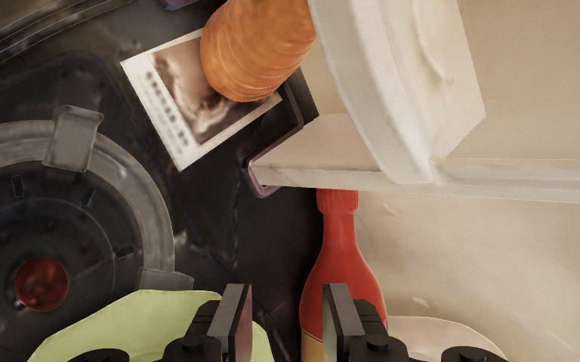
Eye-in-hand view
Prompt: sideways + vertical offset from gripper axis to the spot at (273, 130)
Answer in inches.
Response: Left: 0.2 in; up: 2.1 in.

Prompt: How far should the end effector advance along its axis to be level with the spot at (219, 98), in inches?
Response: About 1.7 in.

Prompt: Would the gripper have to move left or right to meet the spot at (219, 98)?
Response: Left.

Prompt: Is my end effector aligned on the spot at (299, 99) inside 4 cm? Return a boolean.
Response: False

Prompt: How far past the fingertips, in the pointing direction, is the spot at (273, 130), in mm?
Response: About 60 mm.

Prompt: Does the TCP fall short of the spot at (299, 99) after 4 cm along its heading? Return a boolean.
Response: True

